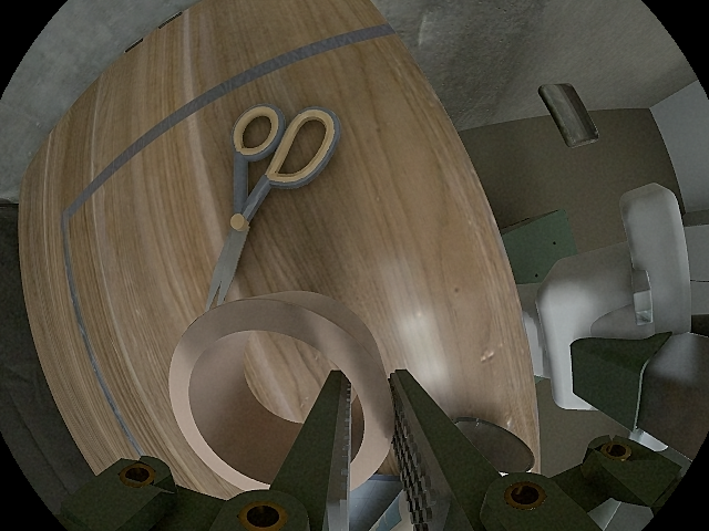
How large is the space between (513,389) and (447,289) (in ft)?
0.39

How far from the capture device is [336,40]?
19.8cm

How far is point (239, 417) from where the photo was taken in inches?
3.90

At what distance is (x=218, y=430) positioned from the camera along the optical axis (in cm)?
8.2

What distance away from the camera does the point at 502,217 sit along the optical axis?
1.04m

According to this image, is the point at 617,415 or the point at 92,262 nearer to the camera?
the point at 92,262

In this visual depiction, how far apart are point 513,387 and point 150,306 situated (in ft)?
1.15

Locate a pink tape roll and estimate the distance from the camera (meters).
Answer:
(218, 350), 0.089 meters

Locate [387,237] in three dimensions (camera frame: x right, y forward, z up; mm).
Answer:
(24, 199, 21)

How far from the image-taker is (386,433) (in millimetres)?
71

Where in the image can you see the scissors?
[224,280]

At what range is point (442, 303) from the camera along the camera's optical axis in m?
0.20

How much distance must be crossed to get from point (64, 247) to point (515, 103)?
1.41m

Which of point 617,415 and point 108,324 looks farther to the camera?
point 617,415

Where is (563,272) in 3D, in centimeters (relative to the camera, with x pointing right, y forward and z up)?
(40.2, 41.1, -1.4)

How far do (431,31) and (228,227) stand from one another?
58.7 centimetres

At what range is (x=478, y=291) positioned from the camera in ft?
0.65

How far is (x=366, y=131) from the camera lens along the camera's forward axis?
0.20 metres
